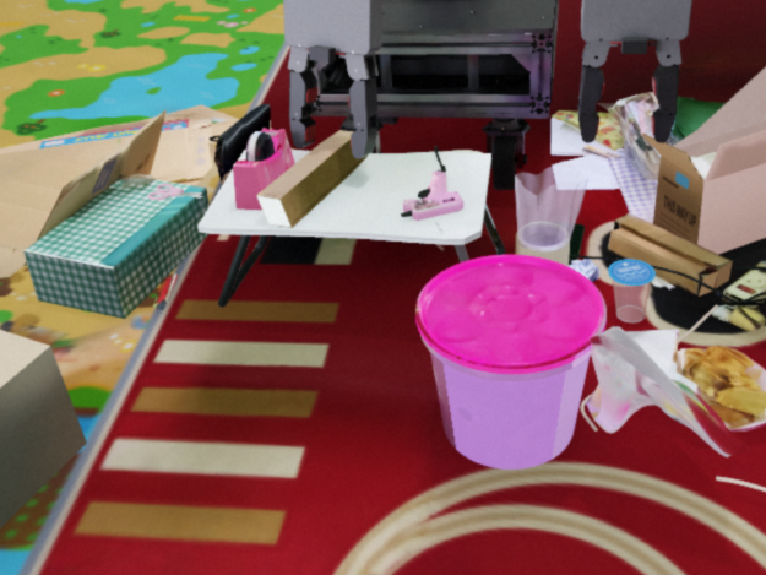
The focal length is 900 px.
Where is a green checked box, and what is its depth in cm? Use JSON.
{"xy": [114, 254], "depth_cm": 172.9}
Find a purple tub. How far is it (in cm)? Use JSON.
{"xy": [546, 426], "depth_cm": 129.4}
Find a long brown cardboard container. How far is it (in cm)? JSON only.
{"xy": [299, 195], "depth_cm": 158.4}
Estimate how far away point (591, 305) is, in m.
1.296
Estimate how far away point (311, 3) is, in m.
1.559
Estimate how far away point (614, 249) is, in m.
1.782
